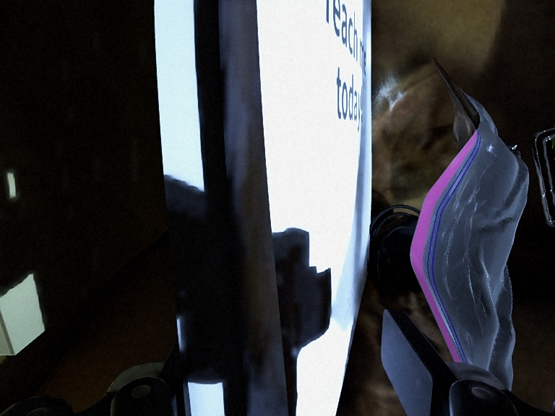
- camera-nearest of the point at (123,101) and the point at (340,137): the point at (340,137)
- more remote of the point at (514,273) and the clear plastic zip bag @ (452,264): the point at (514,273)
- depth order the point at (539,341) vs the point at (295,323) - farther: the point at (539,341)
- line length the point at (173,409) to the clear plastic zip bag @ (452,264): 0.169m
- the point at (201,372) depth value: 0.082m
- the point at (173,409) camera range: 0.066m
